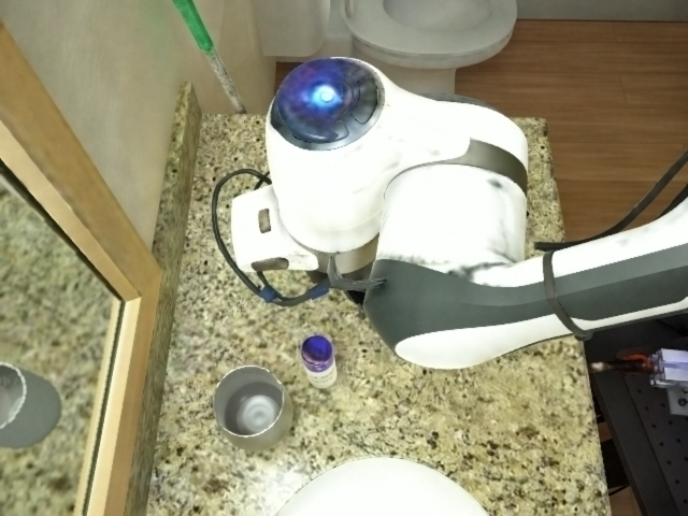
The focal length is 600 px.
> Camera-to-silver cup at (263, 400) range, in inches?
29.5 in.
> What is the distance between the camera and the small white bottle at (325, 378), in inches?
28.5 in.
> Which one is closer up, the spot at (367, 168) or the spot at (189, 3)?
The spot at (367, 168).
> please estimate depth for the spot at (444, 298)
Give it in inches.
13.2 in.
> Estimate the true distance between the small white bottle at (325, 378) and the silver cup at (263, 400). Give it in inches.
3.5 in.
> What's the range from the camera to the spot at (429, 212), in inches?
14.3 in.
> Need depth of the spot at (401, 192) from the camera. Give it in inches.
15.1 in.
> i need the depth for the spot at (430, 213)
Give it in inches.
14.2 in.
